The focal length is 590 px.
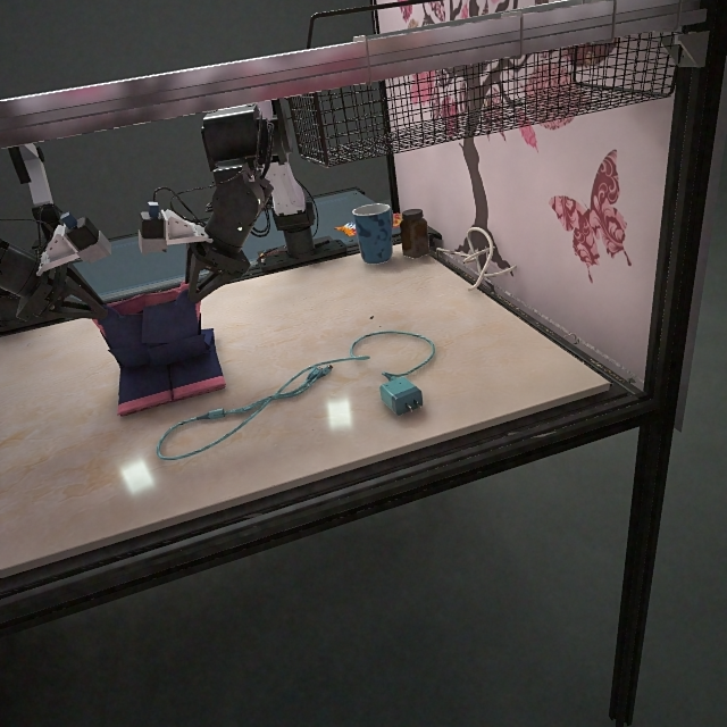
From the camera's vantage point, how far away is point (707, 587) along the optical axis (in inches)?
52.71

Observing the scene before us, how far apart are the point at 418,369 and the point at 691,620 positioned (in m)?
0.93

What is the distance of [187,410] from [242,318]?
0.988 feet

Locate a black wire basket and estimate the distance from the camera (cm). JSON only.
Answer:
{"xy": [352, 145], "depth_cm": 64.5}

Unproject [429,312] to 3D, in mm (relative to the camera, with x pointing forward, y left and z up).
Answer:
(1015, -114, 87)

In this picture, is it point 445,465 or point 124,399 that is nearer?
point 445,465

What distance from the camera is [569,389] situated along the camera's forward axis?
76.3 centimetres

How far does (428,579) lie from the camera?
57.45 inches

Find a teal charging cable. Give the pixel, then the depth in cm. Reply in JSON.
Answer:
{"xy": [214, 415], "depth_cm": 80.9}

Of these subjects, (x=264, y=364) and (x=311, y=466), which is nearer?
(x=311, y=466)

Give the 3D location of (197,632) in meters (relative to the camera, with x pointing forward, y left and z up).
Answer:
(1.416, 0.400, -0.645)

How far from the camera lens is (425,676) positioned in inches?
49.05

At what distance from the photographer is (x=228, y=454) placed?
736 millimetres

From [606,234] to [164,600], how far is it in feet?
4.43

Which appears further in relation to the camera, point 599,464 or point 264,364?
point 599,464

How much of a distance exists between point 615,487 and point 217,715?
1.16m

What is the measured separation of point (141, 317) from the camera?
0.86 meters

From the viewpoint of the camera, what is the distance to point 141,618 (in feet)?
4.83

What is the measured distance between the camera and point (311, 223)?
50.80 inches

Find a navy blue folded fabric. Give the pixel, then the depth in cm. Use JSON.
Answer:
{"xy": [149, 331], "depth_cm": 85.9}
